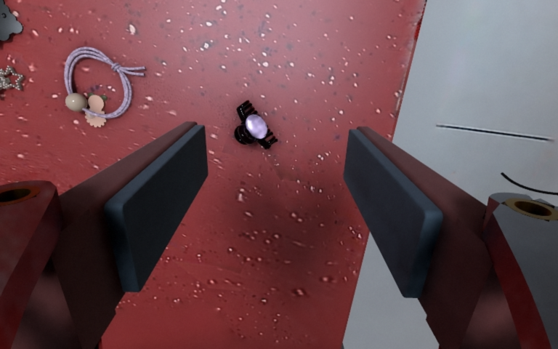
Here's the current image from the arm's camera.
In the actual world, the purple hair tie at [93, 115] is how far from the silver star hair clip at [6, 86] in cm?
7.0

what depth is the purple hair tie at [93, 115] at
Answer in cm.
23.5

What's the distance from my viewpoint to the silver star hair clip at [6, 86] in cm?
23.0

